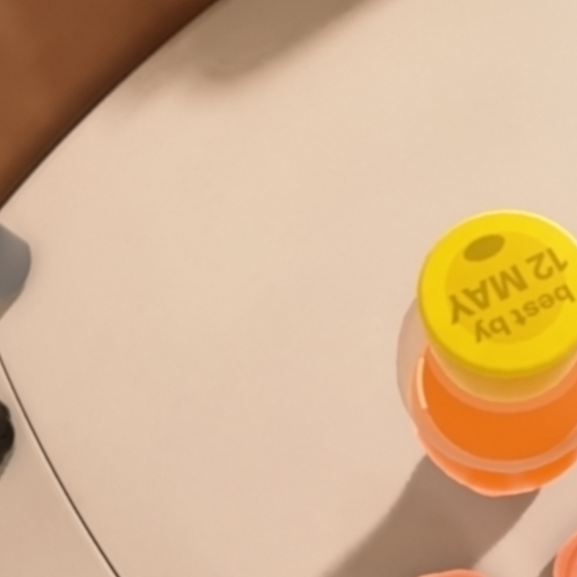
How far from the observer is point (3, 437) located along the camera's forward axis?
0.315 metres

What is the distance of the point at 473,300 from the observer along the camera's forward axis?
0.075 meters

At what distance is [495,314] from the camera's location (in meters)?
0.073

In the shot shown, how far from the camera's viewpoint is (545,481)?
0.401 ft

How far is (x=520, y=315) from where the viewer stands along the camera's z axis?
0.235ft

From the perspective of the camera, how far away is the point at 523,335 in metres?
0.070

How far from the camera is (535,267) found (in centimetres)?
7.4
